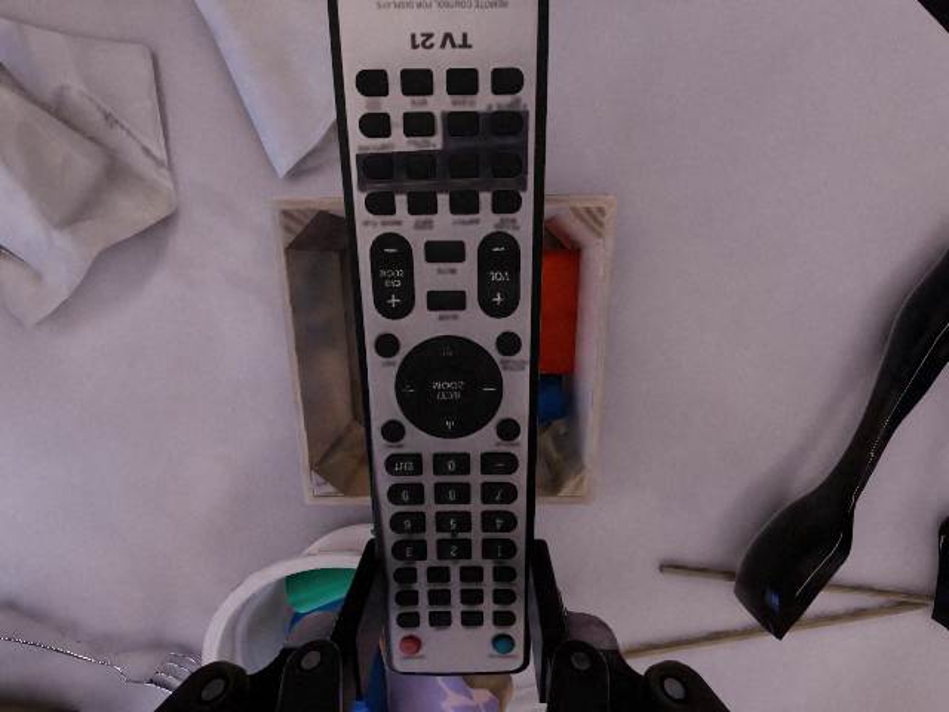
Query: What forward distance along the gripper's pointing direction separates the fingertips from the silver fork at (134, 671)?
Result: The approach depth from the fingertips to the silver fork at (134, 671) is about 3.4 inches.
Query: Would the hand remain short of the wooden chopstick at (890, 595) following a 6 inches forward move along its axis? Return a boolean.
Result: False
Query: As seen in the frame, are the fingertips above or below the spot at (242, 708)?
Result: The fingertips appear above the spot at (242, 708) in the frame.
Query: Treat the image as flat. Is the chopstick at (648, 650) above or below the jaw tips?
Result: The chopstick at (648, 650) appears below the jaw tips in the image.
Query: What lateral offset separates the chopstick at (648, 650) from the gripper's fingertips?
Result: The lateral move that lines the hand up with the chopstick at (648, 650) is 5.0 inches right.
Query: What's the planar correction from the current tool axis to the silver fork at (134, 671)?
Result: The in-plane displacement from the gripper axis to the silver fork at (134, 671) amounts to 8.8 inches left and 6.5 inches down.
